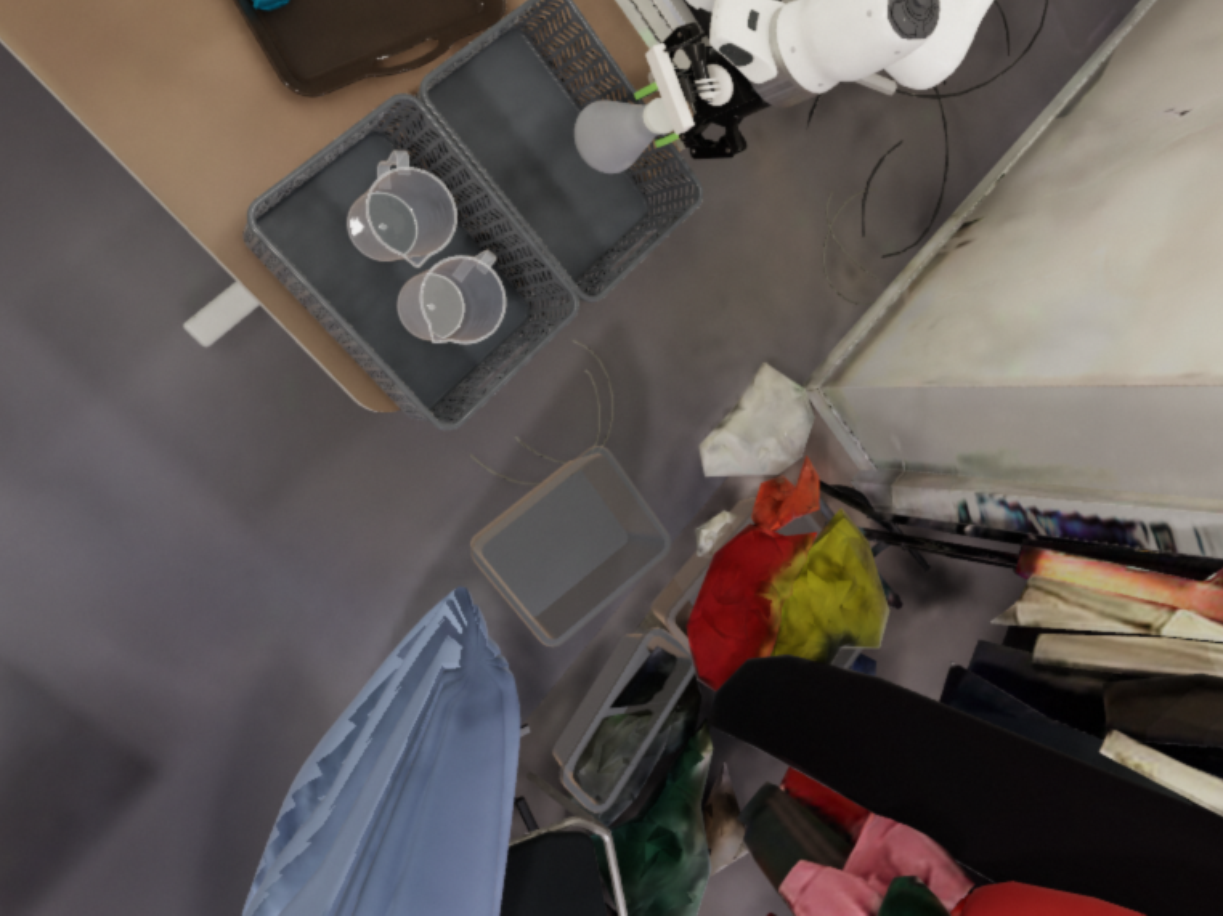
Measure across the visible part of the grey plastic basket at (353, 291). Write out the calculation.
Physical size ≈ 30.6 cm
Edges: (317, 152), (505, 383)
Size in the image = √((505 − 317)² + (383 − 152)²) = 298 px
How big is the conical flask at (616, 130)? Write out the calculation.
Physical size ≈ 8.4 cm
Edges: (616, 101), (616, 173)
Size in the image = 173 − 101 = 72 px
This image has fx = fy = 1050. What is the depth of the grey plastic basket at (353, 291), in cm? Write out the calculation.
Depth = focal length × physical size / size in the image = 1050 × 30.6 / 298 = 107.8 cm
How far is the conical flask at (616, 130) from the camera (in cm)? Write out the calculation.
Depth = focal length × physical size / size in the image = 1050 × 8.4 / 72 = 122.5 cm
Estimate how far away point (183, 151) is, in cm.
109.7
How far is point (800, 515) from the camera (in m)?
2.403
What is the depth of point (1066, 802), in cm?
148.2
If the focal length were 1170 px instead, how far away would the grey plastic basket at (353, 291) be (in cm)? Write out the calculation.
Depth = focal length × physical size / size in the image = 1170 × 30.6 / 298 = 120.1 cm
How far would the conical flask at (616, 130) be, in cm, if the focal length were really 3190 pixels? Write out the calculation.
Depth = focal length × physical size / size in the image = 3190 × 8.4 / 72 = 372.2 cm
